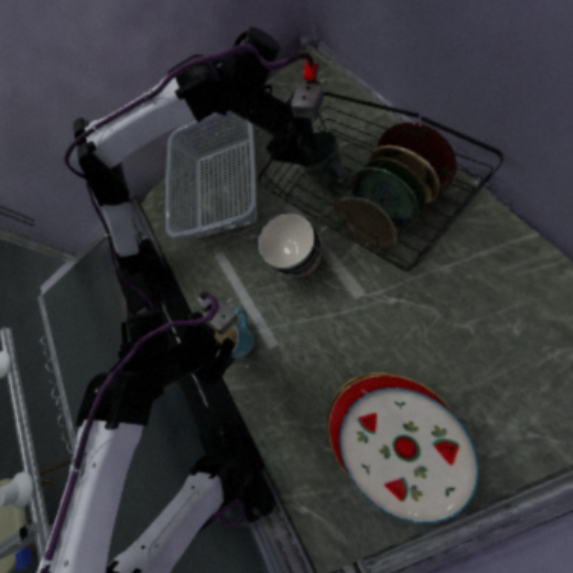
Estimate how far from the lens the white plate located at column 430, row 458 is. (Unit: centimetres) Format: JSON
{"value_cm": 51.9}
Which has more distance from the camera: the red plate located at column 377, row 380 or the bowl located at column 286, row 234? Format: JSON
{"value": "bowl"}
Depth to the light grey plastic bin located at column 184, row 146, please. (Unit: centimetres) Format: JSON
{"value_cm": 88.1}
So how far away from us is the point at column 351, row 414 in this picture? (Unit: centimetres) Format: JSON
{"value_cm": 56.8}
